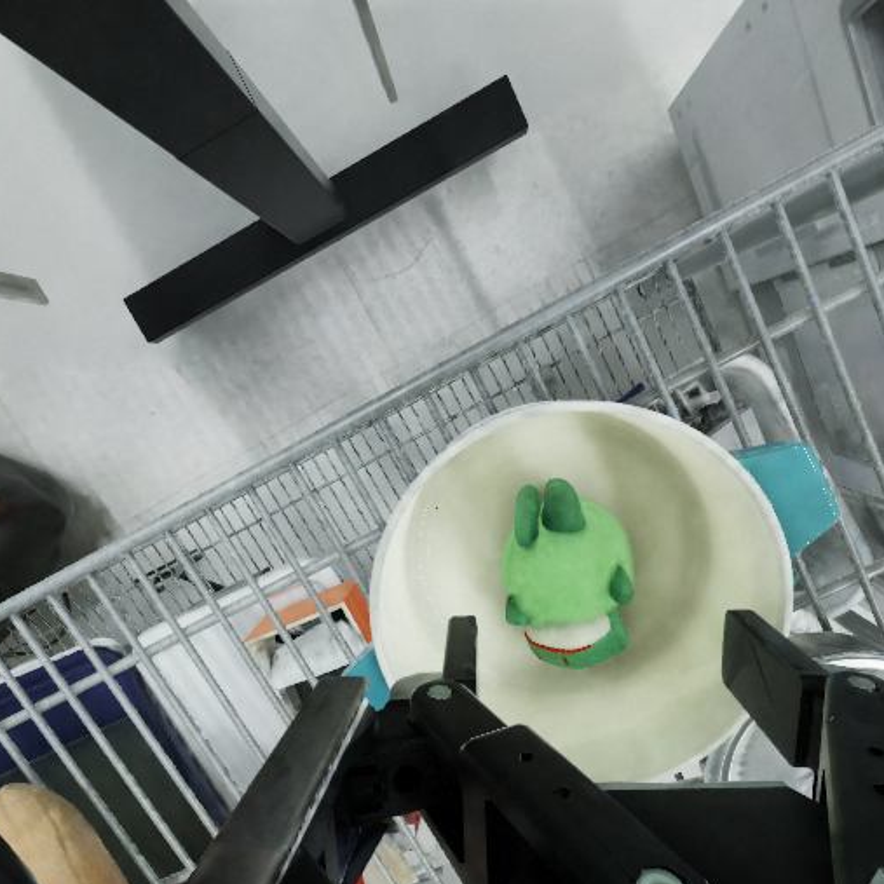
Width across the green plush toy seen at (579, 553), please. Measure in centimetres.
4.7
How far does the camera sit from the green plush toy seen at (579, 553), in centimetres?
19.1
